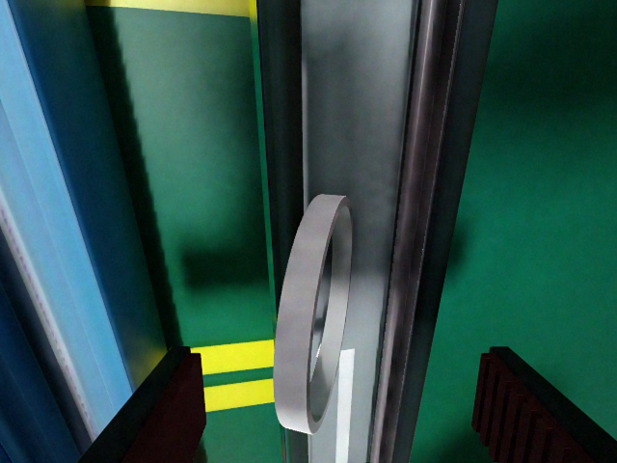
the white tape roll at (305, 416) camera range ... 90 mm
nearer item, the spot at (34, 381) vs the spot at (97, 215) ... The spot at (97, 215)
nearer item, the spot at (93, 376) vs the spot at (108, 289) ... The spot at (108, 289)
